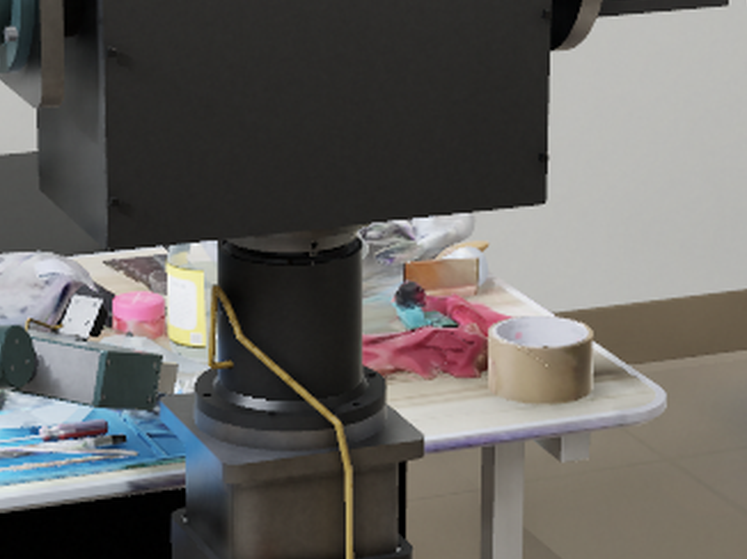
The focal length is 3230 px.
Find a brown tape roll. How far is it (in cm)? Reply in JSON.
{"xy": [544, 349], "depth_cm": 270.8}
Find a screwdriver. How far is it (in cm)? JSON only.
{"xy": [72, 429], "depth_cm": 263.1}
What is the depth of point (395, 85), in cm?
213.0
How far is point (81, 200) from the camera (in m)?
2.14
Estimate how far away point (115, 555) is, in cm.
328.5
